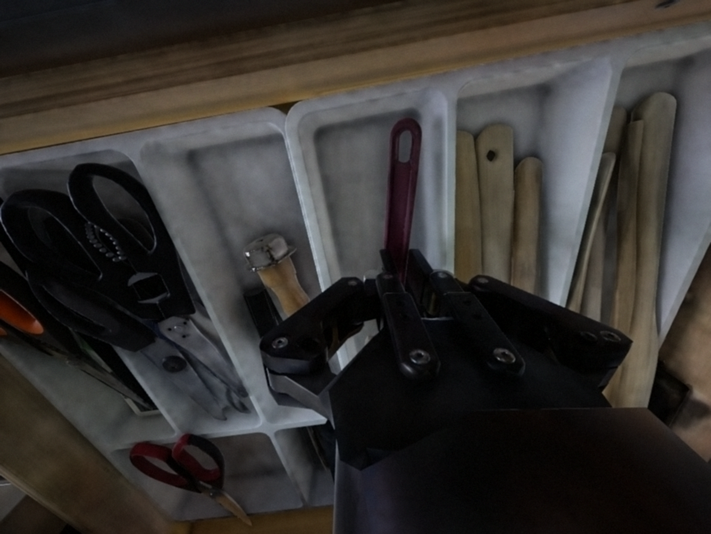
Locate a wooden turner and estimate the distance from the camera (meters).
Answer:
(488, 175), 0.189 meters

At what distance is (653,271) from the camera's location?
201 mm

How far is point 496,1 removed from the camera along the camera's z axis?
3.58 inches

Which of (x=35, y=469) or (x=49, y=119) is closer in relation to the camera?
(x=49, y=119)

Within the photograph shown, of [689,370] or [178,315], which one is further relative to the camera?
[689,370]

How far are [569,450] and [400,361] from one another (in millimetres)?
42

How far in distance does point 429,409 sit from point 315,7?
0.461 ft

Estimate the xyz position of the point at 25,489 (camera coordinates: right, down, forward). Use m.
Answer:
(-0.291, 0.196, 0.217)

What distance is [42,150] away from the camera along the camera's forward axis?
146 mm

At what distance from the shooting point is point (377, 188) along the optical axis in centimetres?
20.2

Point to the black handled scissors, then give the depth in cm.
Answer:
[114, 272], 17.2 cm

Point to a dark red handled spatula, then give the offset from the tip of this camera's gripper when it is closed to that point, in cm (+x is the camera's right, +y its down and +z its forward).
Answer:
(401,229), offset (0.2, -2.3, -0.3)

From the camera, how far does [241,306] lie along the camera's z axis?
234 millimetres

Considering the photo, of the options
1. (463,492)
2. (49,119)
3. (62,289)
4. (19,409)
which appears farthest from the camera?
(19,409)

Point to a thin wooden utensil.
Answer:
(628, 270)

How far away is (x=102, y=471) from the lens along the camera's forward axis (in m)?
0.269

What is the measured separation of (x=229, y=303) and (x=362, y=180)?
155 mm

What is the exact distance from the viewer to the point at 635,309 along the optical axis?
211 mm

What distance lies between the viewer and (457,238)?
19.7 centimetres

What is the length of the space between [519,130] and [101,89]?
245 mm

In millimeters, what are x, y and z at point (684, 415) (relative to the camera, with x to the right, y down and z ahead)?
(315, 142, 236)
